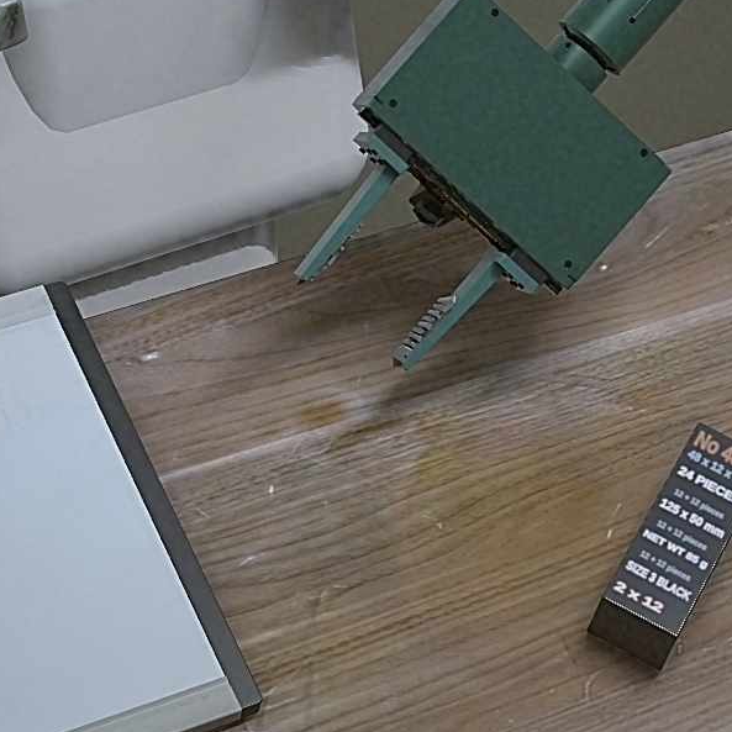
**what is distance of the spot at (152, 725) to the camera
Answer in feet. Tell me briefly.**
Close to 4.9 ft.

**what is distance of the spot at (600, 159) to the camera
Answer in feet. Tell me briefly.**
Close to 5.1 ft.

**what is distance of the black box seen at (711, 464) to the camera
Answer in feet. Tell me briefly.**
Close to 5.2 ft.

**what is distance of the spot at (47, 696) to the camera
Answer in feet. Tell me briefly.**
Close to 4.9 ft.

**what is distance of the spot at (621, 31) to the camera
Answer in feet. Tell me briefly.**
Close to 5.1 ft.

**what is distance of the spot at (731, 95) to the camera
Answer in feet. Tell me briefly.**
Close to 9.6 ft.

